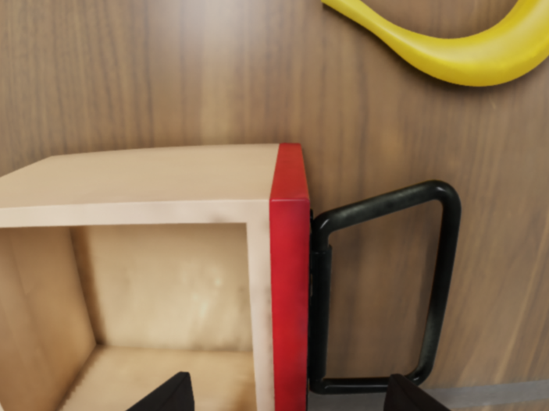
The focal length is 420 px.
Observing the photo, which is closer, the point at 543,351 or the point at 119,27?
the point at 119,27

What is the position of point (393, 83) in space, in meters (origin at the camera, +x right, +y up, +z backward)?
(0.051, 0.054, -0.170)

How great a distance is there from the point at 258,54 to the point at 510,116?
0.388 feet

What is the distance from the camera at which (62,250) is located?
0.18m

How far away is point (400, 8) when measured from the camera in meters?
0.16

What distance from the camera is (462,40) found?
0.480ft

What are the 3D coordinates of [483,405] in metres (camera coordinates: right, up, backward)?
(0.135, -0.127, -0.221)

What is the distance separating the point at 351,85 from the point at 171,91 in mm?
78

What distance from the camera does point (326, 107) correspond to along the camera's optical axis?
174 millimetres

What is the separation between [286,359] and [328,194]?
0.304 feet

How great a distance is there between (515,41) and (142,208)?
15.0 centimetres

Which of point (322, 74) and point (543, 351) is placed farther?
point (543, 351)

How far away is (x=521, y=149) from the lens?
0.572 feet

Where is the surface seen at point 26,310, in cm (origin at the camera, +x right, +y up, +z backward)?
(-10.5, -4.2, -15.0)

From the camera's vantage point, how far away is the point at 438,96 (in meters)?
0.17

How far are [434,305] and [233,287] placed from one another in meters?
0.10

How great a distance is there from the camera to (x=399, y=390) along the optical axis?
92mm

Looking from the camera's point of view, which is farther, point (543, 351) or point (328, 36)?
point (543, 351)

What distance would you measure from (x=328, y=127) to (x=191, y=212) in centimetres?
9.7

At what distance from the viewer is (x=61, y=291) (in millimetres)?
181

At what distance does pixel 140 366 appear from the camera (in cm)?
19.6
